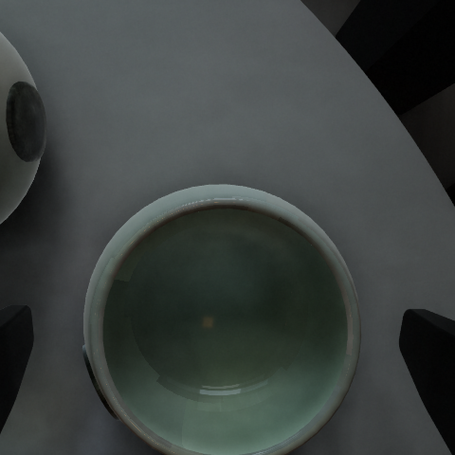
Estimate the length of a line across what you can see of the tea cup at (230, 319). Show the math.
Actual size ≈ 5.8 cm
Endpoints: (83, 319), (361, 319)
Apparent size = 361 - 83 = 278 px
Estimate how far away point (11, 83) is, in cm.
10.7
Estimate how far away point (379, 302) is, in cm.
13.9
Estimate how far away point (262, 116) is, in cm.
14.1
